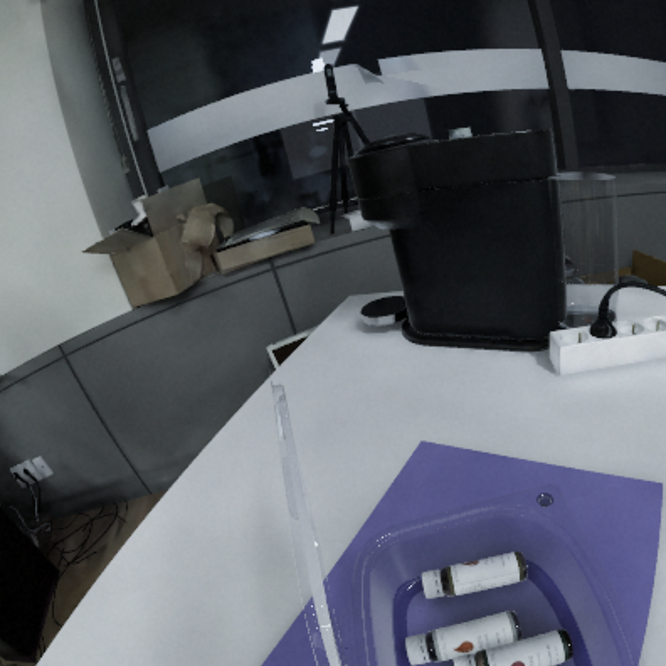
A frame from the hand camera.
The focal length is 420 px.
Which is closer to the camera if you compare the black appliance @ 490,246 and the spot at 73,606?
=> The black appliance @ 490,246.
Estimate the distance between the camera and the white power strip @ 577,348. A rough figure will do.
=> Around 45 cm.
Determine whether the flat carton @ 248,239 is located at a distance greater than 60 cm from the camera.
=> Yes.
Distance of the tripod @ 338,126 from the lens? A rough figure will do.
=> Around 140 cm.
Estimate the distance between the camera and the open carton @ 187,244. A rough figure will do.
=> Around 134 cm.
